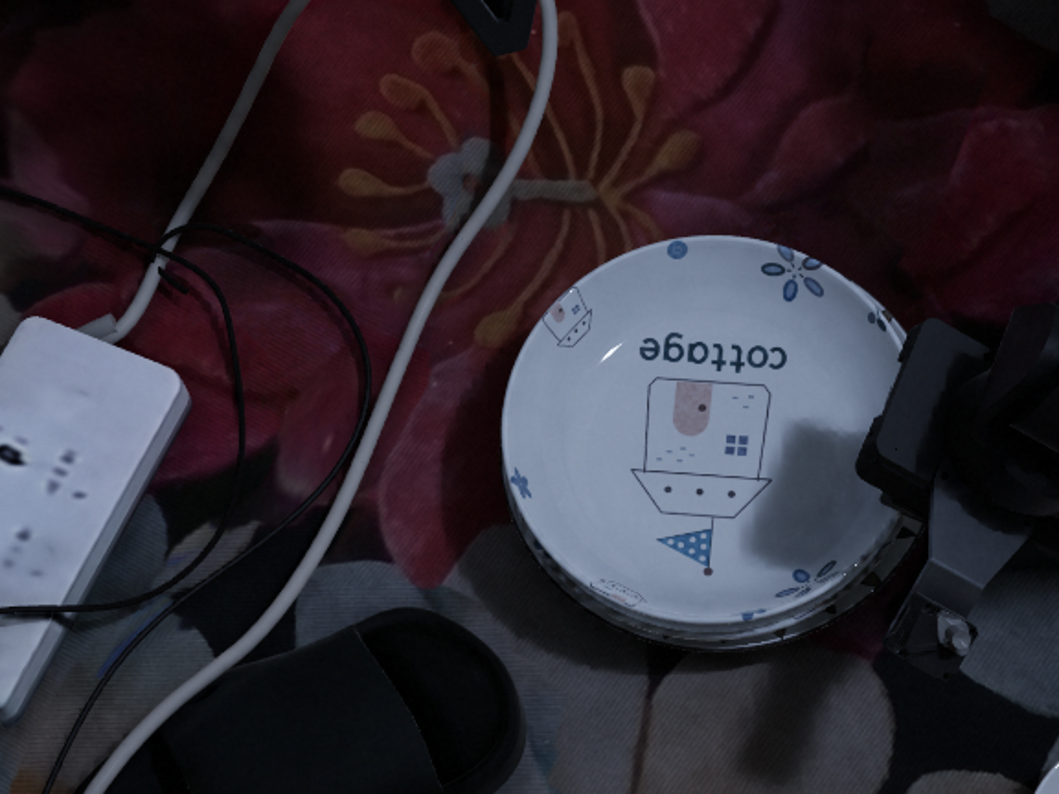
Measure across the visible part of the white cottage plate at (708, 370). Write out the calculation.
Real size ≈ 17.9 cm
Edge pixels: (699, 624), (703, 235)
Size in pixels = sqrt((703 - 699)^2 + (624 - 235)^2) = 389 px
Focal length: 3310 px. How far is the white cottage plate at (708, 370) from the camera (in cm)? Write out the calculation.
Distance = focal length * real size / size in pixels = 3310 * 17.9 / 389 = 152.3 cm
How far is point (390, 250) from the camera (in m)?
1.561
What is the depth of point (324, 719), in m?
1.410
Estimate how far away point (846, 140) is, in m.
1.567
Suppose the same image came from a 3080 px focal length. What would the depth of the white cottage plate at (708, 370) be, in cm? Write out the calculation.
Distance = focal length * real size / size in pixels = 3080 * 17.9 / 389 = 141.7 cm
